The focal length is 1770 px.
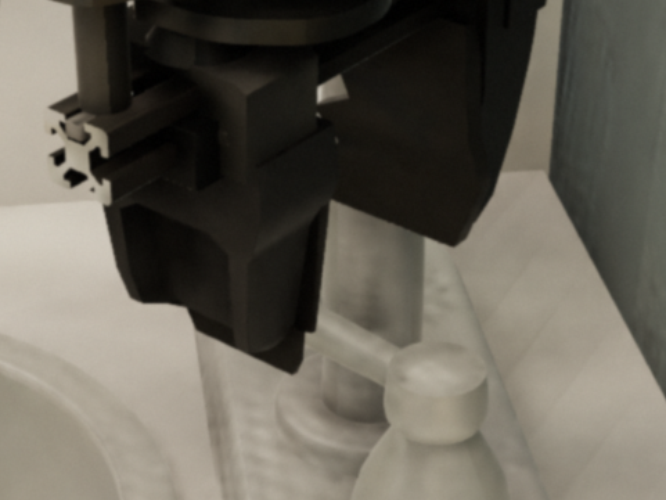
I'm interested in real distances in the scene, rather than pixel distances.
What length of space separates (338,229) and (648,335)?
103 mm

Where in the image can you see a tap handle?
(427,482)

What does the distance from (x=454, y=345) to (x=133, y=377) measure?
0.113m

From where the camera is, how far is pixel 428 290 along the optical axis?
0.383 meters

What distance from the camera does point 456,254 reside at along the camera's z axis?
1.391 feet

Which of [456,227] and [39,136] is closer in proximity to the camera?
[456,227]

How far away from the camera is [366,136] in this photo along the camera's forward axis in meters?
0.268

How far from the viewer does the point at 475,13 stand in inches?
9.81

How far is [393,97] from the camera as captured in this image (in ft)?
0.854

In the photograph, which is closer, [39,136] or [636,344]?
[636,344]

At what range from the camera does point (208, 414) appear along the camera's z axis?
36.6 centimetres

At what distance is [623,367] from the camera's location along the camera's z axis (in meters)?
0.383

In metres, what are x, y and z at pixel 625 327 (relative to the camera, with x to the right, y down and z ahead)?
(0.065, 0.017, 0.397)

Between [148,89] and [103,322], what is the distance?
188mm

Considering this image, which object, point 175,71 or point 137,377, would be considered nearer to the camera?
point 175,71

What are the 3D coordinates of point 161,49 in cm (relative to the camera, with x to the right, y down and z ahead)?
(-2.1, -2.4, 21.3)

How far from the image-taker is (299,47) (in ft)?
0.709

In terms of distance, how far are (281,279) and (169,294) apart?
0.023 metres
